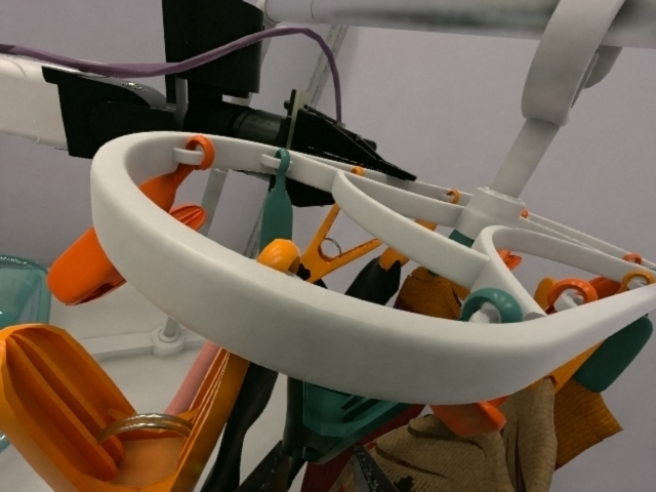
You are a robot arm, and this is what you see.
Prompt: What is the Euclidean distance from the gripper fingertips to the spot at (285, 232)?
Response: 89 millimeters in a straight line.

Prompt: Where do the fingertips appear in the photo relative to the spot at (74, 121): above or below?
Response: The fingertips appear below the spot at (74, 121) in the photo.

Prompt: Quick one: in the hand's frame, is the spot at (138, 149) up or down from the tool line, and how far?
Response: You'd move 95 millimeters up.

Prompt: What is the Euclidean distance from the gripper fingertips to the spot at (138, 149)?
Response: 105 millimeters in a straight line.

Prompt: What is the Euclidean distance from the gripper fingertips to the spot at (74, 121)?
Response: 265 millimeters in a straight line.

